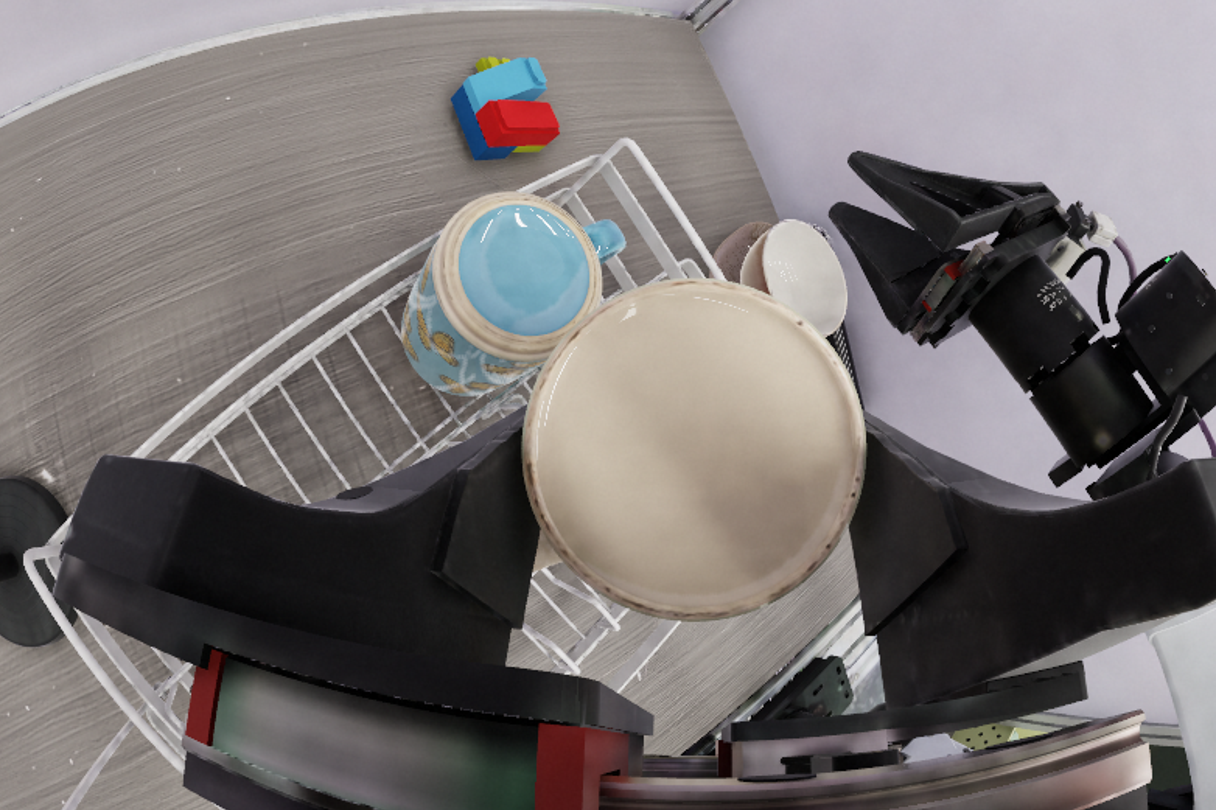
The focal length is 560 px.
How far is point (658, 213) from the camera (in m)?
0.496
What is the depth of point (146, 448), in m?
0.170
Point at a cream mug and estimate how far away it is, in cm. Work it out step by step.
Location: (702, 506)
Edge pixels: (522, 450), (865, 450)
Size in pixels = 865 − 522 = 343 px
True size ≈ 7.2 cm
Distance = focal length × true size ÷ size in pixels = 560 × 7.2 ÷ 343 = 11.8 cm
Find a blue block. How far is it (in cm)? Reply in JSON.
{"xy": [493, 84], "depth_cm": 36.5}
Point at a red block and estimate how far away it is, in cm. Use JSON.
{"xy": [520, 128], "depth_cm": 37.4}
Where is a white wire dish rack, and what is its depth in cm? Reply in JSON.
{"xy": [230, 412], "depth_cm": 23.8}
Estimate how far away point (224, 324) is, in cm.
27.6
